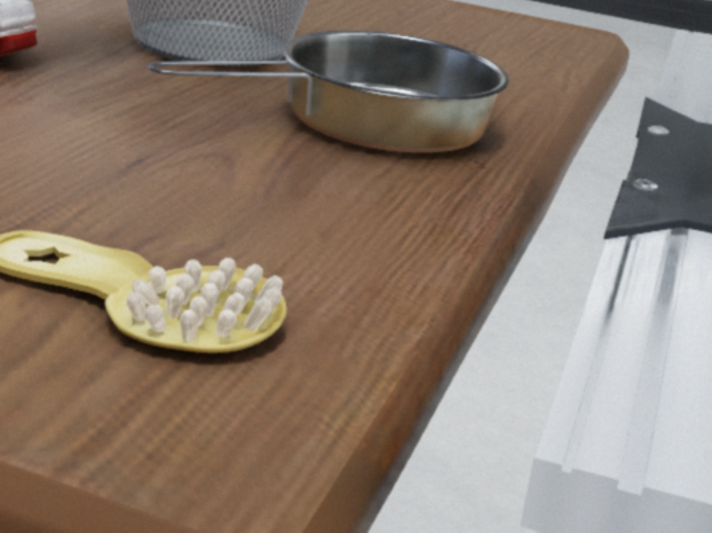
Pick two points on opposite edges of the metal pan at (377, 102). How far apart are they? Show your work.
Physical size ≈ 12.8 cm
Edge pixels: (207, 61), (492, 108)
Apparent size = √((492 - 207)² + (108 - 61)²) = 289 px
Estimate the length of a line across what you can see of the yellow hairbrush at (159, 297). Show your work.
Physical size ≈ 8.5 cm
Edge pixels: (23, 278), (285, 315)
Apparent size = √((285 - 23)² + (315 - 278)²) = 265 px
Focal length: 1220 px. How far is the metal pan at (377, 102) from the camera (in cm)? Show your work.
Depth = focal length × physical size / apparent size = 1220 × 12.8 / 289 = 54.0 cm
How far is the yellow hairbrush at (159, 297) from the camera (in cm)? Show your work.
Depth = focal length × physical size / apparent size = 1220 × 8.5 / 265 = 39.1 cm
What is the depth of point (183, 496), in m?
0.296
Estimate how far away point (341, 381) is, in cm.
35.3
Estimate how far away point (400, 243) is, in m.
0.447
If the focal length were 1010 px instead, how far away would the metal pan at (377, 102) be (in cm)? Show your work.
Depth = focal length × physical size / apparent size = 1010 × 12.8 / 289 = 44.7 cm
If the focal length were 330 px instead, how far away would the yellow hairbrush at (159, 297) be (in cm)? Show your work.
Depth = focal length × physical size / apparent size = 330 × 8.5 / 265 = 10.6 cm
